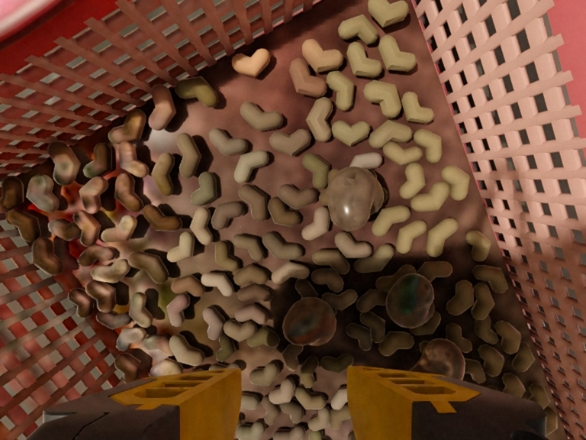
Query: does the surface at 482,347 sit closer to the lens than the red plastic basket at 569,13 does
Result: Nope.
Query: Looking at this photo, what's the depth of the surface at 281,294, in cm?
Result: 15.9 centimetres.
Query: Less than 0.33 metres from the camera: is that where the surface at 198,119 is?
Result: Yep.
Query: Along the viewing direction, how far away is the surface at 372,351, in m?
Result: 0.168 metres.
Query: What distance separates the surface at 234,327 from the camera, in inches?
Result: 6.2 inches.
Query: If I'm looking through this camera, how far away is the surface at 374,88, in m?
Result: 0.125 metres.
